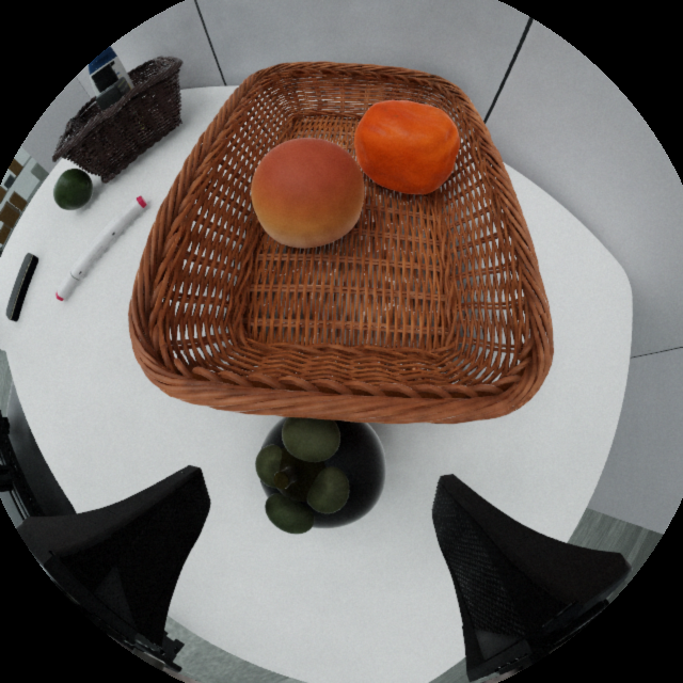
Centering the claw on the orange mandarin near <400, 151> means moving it 0.044 m right and 0.161 m up.
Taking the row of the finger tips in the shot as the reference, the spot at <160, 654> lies below it.
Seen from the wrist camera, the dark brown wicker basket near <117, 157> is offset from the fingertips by 0.276 m left.
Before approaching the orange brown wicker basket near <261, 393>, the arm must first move 0.019 m left and 0.038 m up.
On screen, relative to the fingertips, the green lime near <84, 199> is higher.
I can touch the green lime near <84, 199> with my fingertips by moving 0.335 m left, 0.230 m up and 0.138 m forward.
